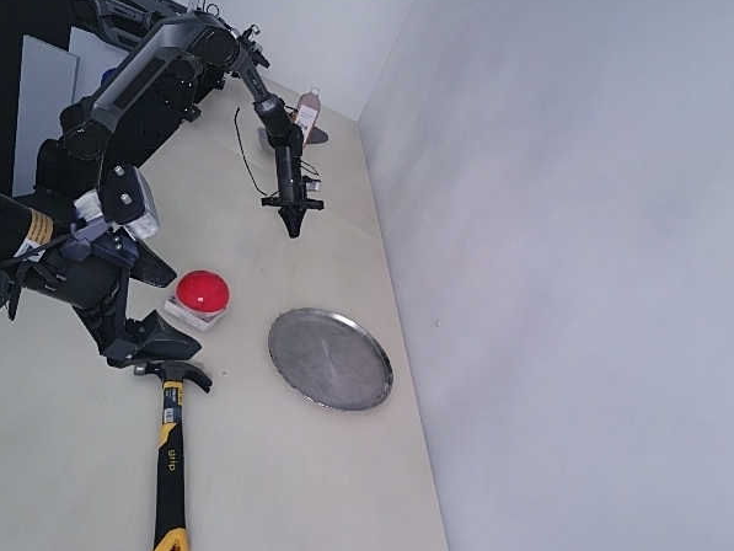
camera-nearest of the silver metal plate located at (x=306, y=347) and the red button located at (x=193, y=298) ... the red button
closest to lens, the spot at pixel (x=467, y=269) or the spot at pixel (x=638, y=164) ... the spot at pixel (x=638, y=164)
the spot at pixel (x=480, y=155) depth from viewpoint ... 0.986 meters
